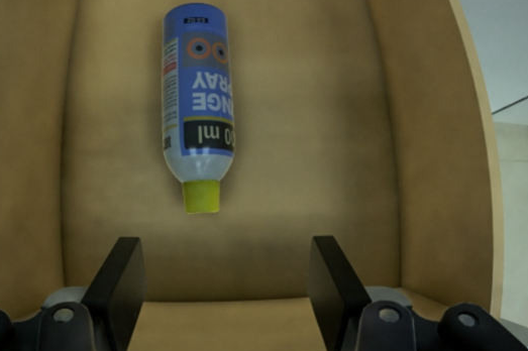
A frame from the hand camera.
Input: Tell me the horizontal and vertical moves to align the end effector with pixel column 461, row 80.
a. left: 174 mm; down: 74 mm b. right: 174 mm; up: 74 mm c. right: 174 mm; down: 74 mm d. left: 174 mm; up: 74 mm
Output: b. right: 174 mm; up: 74 mm
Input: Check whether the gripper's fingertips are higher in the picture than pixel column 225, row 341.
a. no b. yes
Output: b. yes
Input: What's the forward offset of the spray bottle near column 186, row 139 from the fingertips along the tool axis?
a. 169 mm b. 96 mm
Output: a. 169 mm
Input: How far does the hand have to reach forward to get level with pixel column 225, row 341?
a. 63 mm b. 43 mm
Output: a. 63 mm
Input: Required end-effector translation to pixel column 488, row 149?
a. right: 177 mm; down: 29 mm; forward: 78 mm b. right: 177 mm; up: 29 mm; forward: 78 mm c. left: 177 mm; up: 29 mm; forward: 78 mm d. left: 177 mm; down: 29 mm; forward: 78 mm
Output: b. right: 177 mm; up: 29 mm; forward: 78 mm
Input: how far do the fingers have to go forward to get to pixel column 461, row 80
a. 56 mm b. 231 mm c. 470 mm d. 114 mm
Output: d. 114 mm
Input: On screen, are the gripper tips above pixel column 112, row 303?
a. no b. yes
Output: b. yes
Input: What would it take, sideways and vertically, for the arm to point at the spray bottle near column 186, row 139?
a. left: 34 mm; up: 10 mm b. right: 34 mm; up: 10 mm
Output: a. left: 34 mm; up: 10 mm
